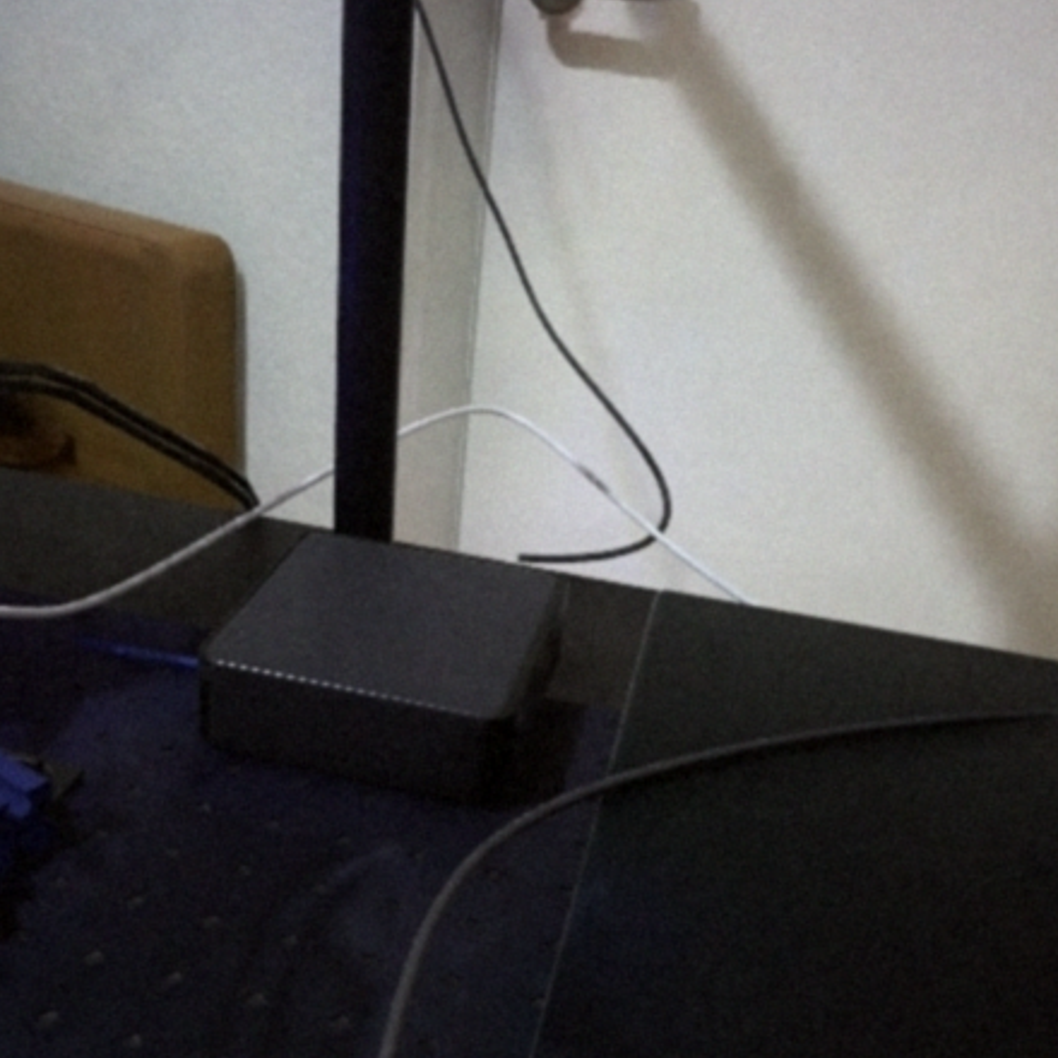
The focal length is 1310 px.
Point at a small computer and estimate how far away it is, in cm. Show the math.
Location: (421, 686)
Edge pixels: (218, 626), (543, 695)
Size in the image = sqrt((543 - 218)^2 + (695 - 626)^2) = 332 px
True size ≈ 12.1 cm
Depth = focal length * true size / size in the image = 1310 * 12.1 / 332 = 47.7 cm
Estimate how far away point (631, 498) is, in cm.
132.1
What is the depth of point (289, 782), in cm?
46.4
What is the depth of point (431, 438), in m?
1.368
